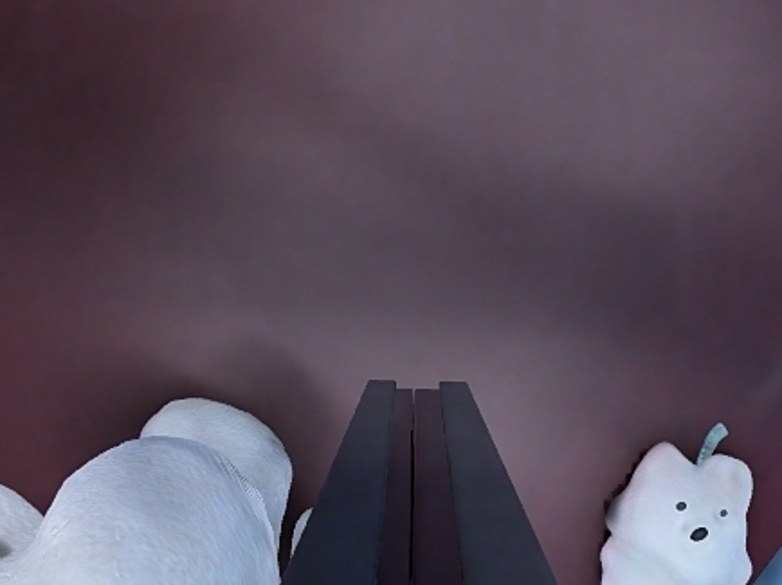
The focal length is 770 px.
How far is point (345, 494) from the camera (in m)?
0.06
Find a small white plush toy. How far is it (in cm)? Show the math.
Position in the image: (700, 510)
Edge pixels: (609, 530), (745, 533)
Size in the image = √((745 - 609)² + (533 - 530)²) = 136 px
Physical size ≈ 5.0 cm
Distance from the camera = focal length · physical size / size in the image = 770 · 5.0 / 136 = 28.3 cm
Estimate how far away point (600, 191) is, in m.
0.29
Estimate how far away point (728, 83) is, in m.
0.28
